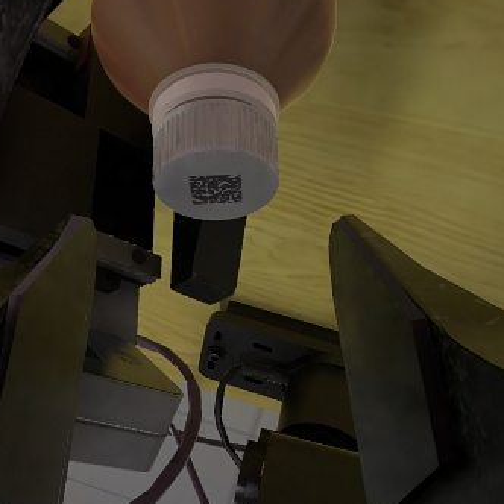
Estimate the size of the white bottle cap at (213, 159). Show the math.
Physical size: about 2.7 cm
Edge pixels: (153, 159), (277, 159)
Size in pixels = 277 - 153 = 124 px
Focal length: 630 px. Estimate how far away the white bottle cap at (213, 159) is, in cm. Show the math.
Depth = focal length * physical size / size in pixels = 630 * 2.7 / 124 = 13.7 cm
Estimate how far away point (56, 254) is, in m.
0.115
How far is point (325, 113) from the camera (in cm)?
38.0
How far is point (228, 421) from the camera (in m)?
1.830
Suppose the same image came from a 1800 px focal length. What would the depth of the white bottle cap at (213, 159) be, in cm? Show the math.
Depth = focal length * physical size / size in pixels = 1800 * 2.7 / 124 = 39.2 cm
